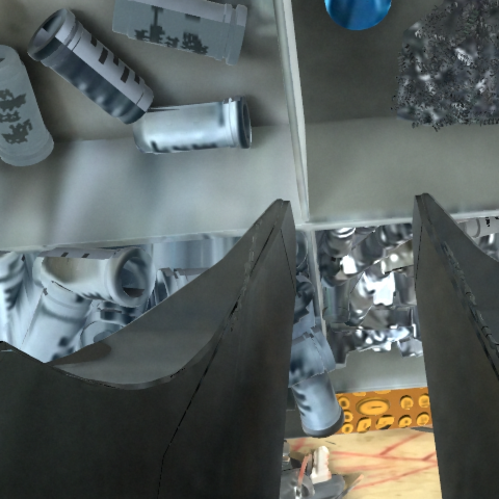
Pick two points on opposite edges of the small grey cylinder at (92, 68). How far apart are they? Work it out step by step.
Physical span ≈ 1.2 cm
Edge pixels: (77, 88), (108, 50)
Span in pixels = √((108 − 77)² + (88 − 50)²) = 49 px
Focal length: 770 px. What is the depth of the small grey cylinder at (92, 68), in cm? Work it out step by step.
Distance from the camera = focal length × physical span ÷ span in pixels = 770 × 1.2 ÷ 49 = 18.9 cm
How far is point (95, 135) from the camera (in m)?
0.220
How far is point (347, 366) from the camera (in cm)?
26.4
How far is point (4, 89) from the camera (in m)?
0.191
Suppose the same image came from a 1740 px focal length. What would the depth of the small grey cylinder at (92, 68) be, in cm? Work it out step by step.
Distance from the camera = focal length × physical span ÷ span in pixels = 1740 × 1.2 ÷ 49 = 42.6 cm
